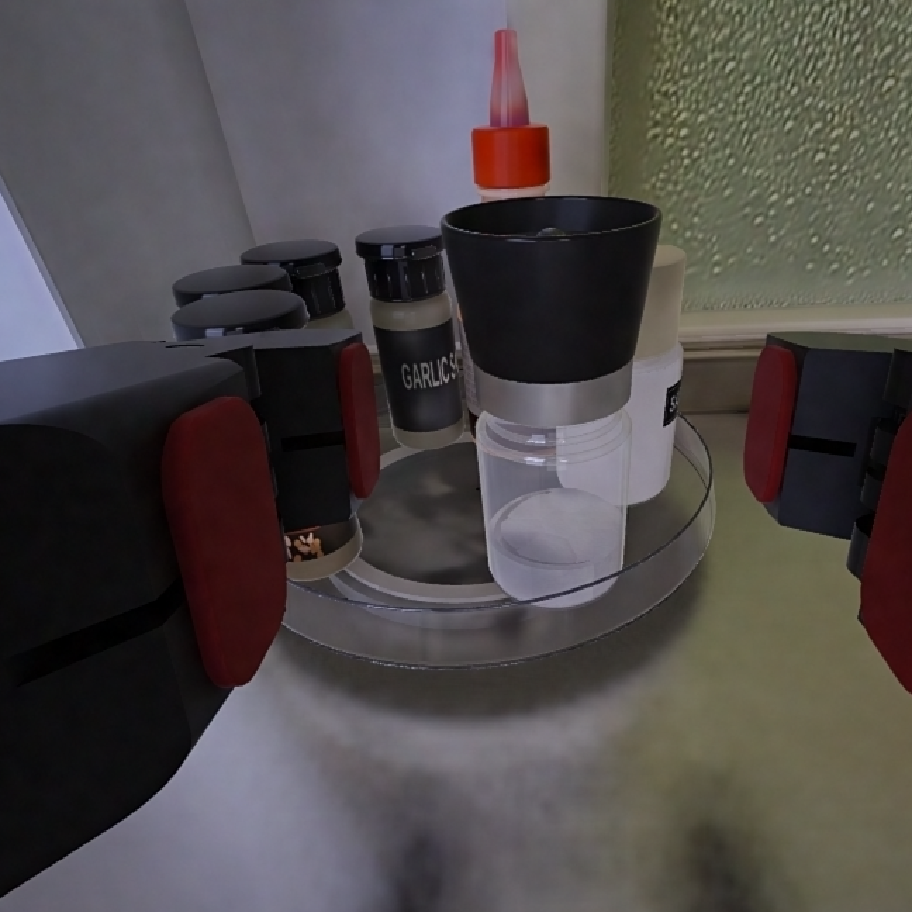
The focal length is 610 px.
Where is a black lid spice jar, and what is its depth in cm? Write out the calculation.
Location: (422, 417)
Edges: (409, 302), (426, 450)
Span in the image = sqrt((426 - 409)^2 + (450 - 302)^2) = 149 px
Actual span: about 7.3 cm
Depth = focal length * actual span / span in the image = 610 * 7.3 / 149 = 29.9 cm
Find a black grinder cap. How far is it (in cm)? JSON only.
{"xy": [553, 287], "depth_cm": 15.2}
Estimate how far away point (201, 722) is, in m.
0.07
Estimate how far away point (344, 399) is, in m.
0.13
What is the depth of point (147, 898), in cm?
16.7
